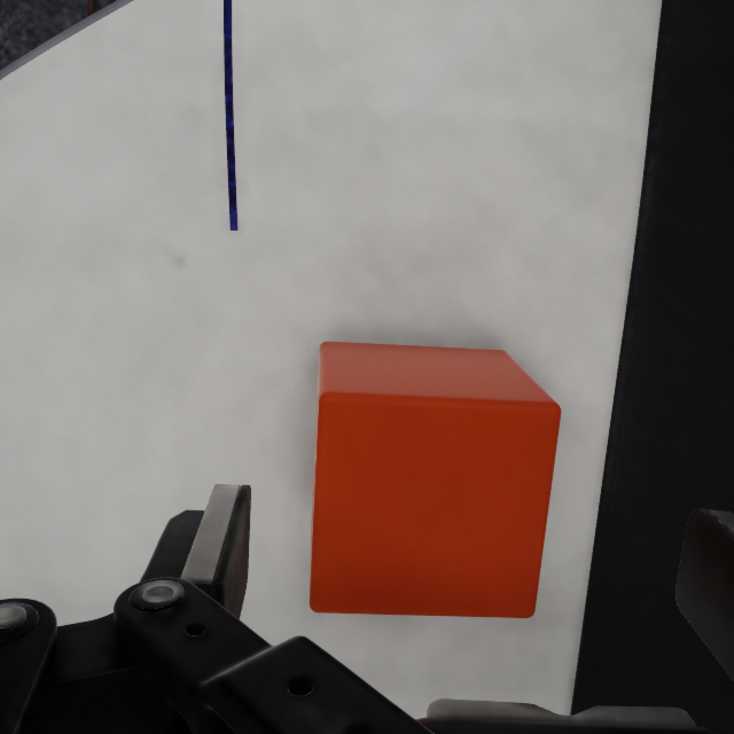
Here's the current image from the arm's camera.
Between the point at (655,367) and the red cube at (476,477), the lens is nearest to the red cube at (476,477).
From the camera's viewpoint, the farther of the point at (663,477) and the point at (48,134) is the point at (663,477).
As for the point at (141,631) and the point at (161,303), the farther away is the point at (161,303).
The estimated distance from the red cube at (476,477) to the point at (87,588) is twelve centimetres.
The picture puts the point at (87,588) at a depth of twenty-two centimetres.
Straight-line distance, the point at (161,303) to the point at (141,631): twelve centimetres.
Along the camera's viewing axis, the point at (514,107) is nineteen centimetres out.
